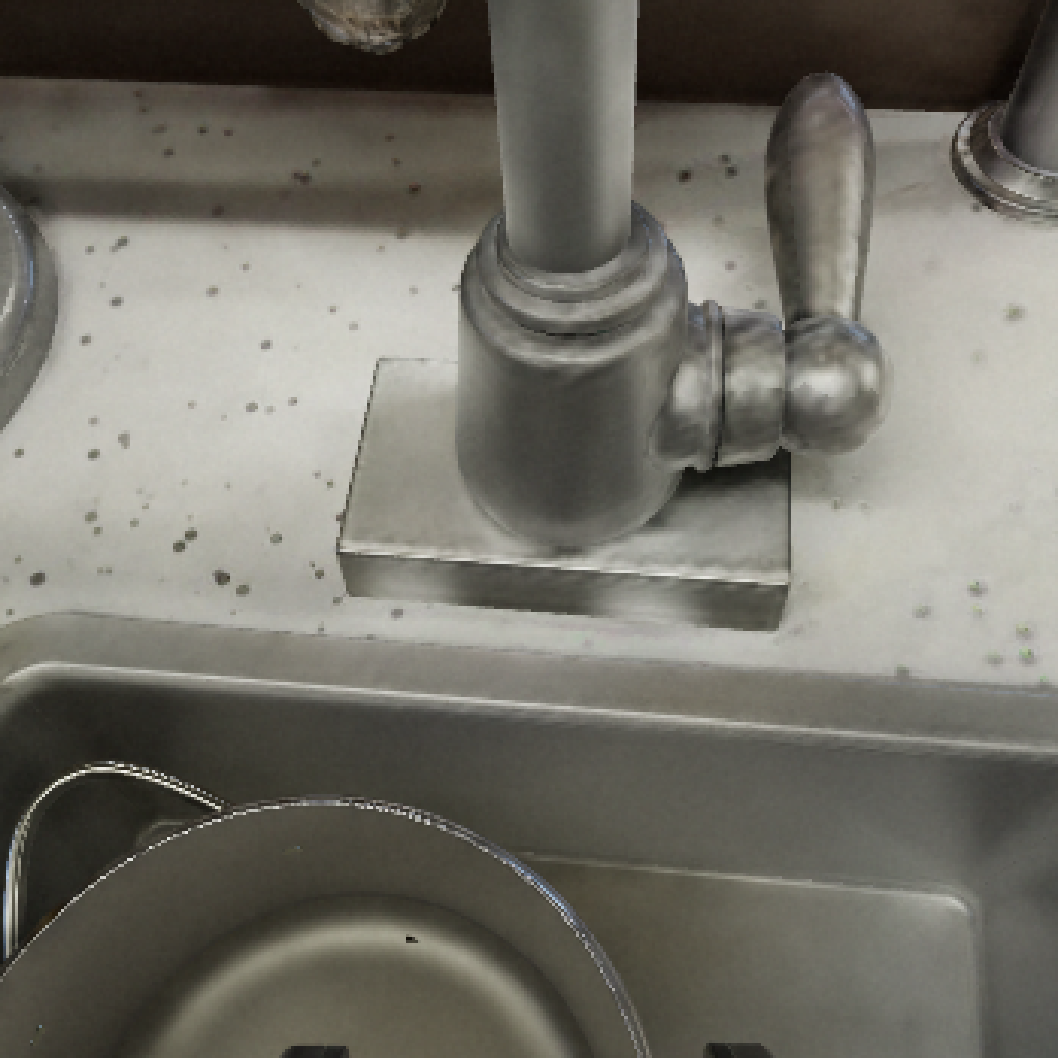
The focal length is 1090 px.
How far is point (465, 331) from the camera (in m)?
0.181
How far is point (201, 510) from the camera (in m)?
0.242
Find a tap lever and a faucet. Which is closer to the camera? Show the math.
Tap lever: pixel (823, 222), depth ≈ 19.8 cm
Faucet: pixel (577, 92), depth ≈ 14.1 cm
Comparison: 14.1 < 19.8
Closer: faucet
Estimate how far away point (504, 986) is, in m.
0.254
